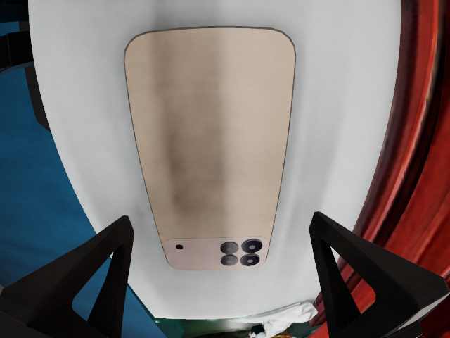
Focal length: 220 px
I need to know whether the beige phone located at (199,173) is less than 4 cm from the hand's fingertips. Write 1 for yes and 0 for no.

1

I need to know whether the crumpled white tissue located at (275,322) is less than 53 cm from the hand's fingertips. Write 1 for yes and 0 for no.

1

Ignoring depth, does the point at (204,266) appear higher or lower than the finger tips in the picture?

lower

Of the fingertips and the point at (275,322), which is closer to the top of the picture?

the fingertips

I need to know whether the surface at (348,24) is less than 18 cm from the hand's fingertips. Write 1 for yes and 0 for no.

1

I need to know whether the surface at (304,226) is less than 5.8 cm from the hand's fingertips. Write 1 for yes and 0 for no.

0

